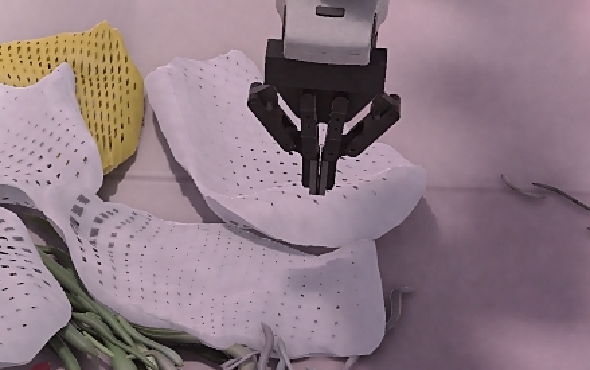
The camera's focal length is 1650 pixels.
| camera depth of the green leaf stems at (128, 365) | 1.3 meters |
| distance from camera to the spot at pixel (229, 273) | 1.4 meters |
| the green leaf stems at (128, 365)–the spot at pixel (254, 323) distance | 0.1 meters |
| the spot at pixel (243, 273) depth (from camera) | 1.4 meters |
